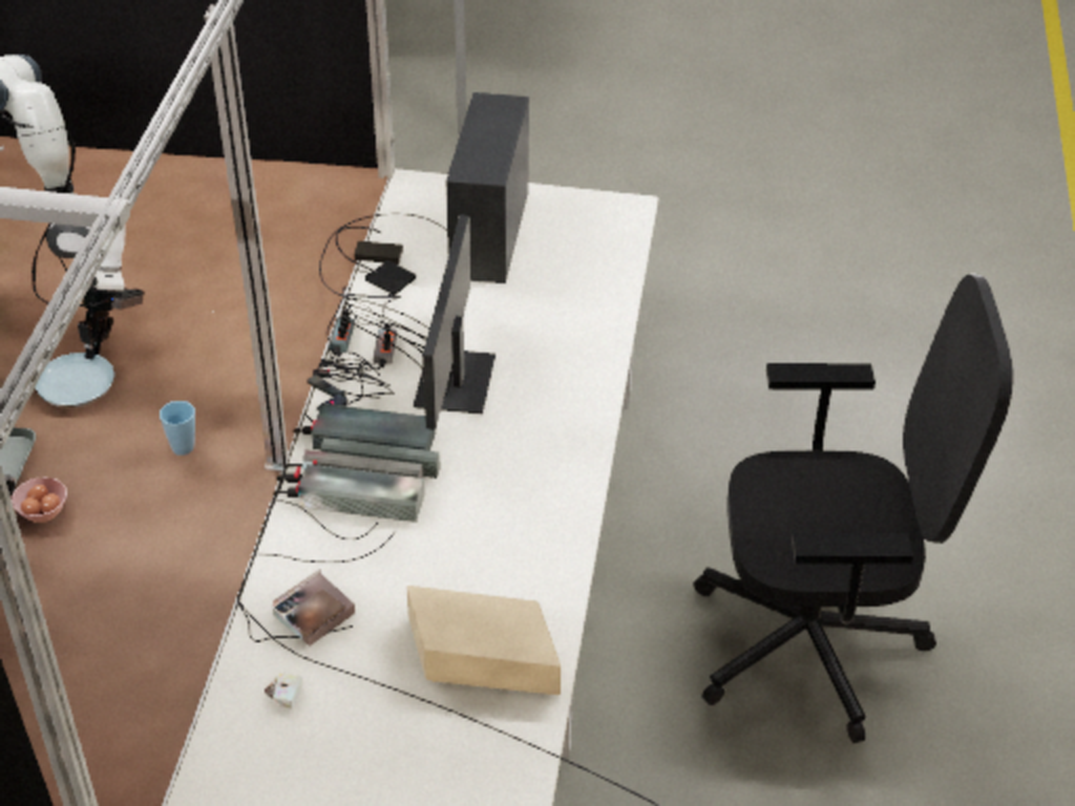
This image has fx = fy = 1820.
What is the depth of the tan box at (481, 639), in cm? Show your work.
Physical span ≈ 28.8 cm
Opposite edges: (413, 632), (554, 648)
Span in pixels = √((554 − 413)² + (648 − 632)²) = 142 px
Depth = focal length × physical span / span in pixels = 1820 × 28.8 / 142 = 369.1 cm
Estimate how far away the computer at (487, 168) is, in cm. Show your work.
Physical span ≈ 51.6 cm
Opposite edges: (487, 92), (487, 283)
Span in pixels = 283 − 92 = 191 px
Depth = focal length × physical span / span in pixels = 1820 × 51.6 / 191 = 491.7 cm
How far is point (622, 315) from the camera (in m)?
4.598
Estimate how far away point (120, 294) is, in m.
4.326
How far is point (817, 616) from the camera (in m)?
4.618
